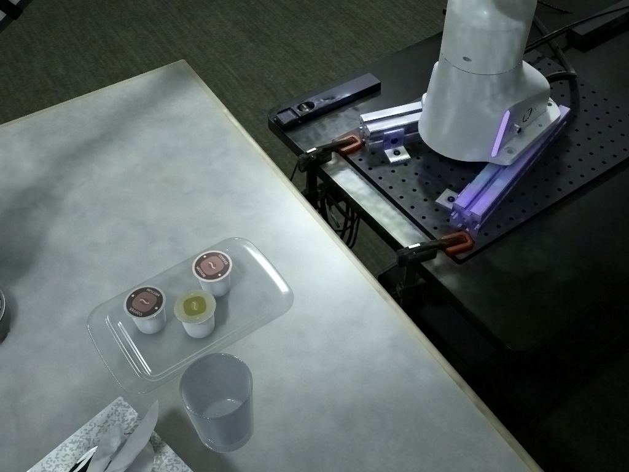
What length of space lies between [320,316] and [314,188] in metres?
0.303

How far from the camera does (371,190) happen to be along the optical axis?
1044 mm

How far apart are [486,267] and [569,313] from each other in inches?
4.92

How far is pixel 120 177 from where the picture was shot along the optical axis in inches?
40.82

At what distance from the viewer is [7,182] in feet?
3.392

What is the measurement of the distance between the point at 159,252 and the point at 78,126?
324 millimetres

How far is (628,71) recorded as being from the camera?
1.230 metres

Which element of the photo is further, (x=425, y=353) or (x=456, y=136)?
(x=456, y=136)

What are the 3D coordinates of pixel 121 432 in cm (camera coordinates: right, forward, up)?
(-17.4, 61.0, -17.8)

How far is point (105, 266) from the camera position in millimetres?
924

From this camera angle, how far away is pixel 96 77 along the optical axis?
96.69 inches

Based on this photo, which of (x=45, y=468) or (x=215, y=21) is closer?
(x=45, y=468)

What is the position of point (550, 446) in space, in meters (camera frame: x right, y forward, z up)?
(0.531, 1.524, -0.474)

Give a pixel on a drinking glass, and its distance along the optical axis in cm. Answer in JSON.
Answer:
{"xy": [213, 393], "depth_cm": 76.6}

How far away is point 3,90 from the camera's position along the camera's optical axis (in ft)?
7.915

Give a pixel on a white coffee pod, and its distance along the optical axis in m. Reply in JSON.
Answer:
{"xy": [140, 301], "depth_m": 0.825}

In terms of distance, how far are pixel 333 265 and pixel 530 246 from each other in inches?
11.34

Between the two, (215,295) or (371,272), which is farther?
(371,272)

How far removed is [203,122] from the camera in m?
1.119
